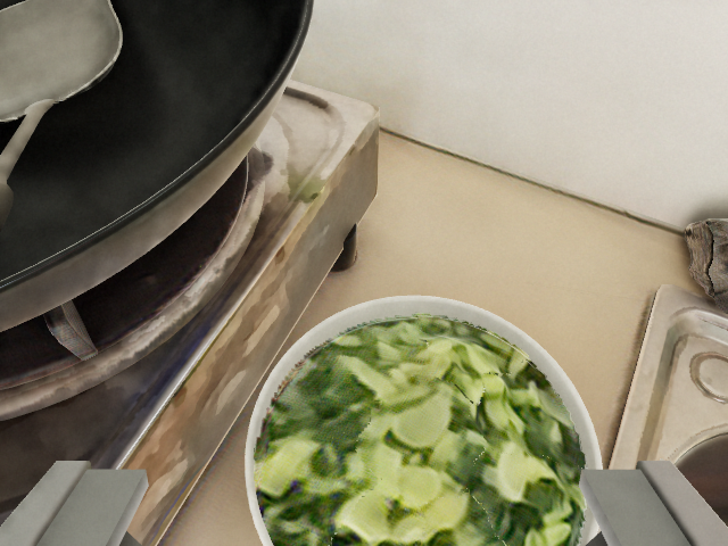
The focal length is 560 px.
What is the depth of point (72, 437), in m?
0.22
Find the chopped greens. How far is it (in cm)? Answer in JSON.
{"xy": [439, 424], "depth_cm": 23.5}
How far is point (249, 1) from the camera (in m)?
0.28
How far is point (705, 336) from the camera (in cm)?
37.3
